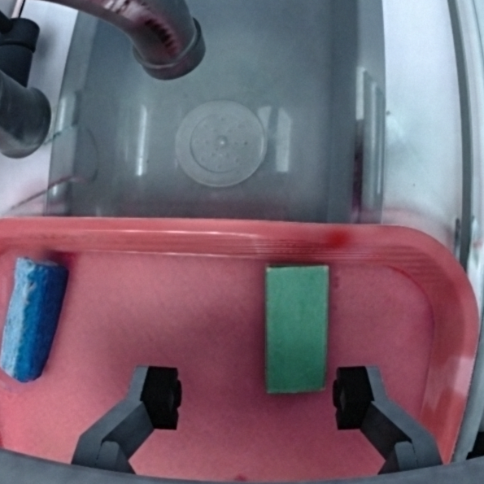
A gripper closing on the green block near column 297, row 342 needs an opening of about 0.029 meters.
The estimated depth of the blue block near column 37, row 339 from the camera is 0.166 meters.
